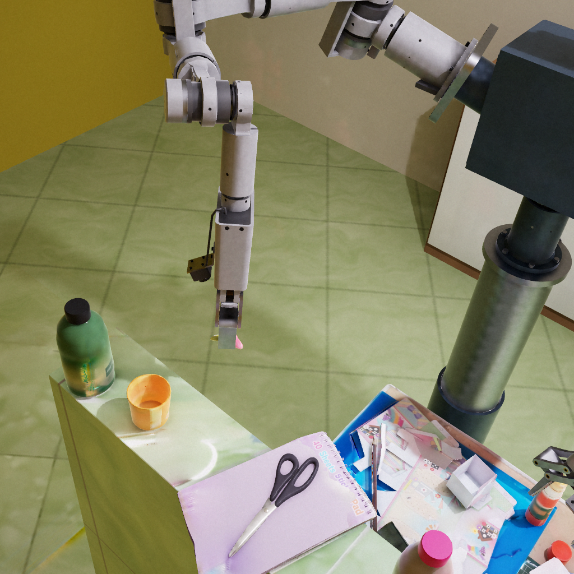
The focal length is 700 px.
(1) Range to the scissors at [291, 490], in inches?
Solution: About 34.0 in.
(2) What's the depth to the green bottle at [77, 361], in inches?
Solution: About 35.5 in.
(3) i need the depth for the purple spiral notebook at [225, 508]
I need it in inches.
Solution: About 33.4 in.
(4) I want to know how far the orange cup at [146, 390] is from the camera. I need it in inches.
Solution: About 37.1 in.
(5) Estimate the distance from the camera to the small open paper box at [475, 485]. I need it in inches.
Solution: About 44.7 in.
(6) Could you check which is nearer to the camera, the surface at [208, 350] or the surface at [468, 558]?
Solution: The surface at [468, 558].
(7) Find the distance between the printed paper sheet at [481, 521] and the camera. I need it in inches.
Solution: About 43.2 in.
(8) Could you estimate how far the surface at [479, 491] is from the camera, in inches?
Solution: About 42.3 in.
